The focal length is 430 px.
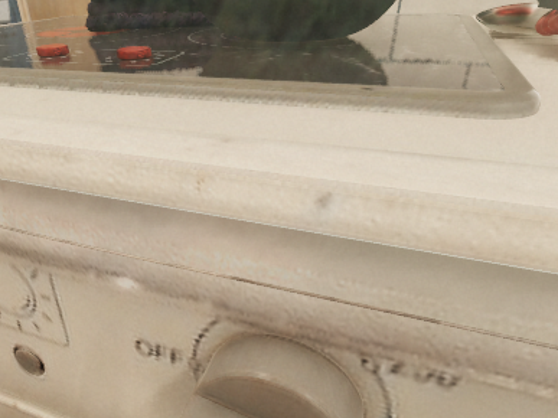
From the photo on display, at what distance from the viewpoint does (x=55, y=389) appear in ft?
0.469

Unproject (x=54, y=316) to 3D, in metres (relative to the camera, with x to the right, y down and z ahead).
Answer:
(-0.071, 0.034, 0.122)

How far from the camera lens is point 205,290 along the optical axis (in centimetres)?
10.0

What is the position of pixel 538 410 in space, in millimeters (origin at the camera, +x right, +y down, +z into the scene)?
(49, 40, 90)

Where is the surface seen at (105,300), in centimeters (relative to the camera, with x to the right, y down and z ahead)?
(-4.9, 2.6, 11.2)

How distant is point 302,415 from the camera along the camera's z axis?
9.0 cm

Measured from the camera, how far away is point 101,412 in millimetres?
141

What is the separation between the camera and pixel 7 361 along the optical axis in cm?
14.4

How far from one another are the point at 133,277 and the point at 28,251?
1.38 inches

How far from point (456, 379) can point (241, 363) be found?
0.145ft

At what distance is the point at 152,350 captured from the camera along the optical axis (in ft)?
0.381

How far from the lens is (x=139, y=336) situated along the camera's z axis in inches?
4.53

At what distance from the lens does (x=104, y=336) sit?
12.0cm

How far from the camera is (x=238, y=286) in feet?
0.317
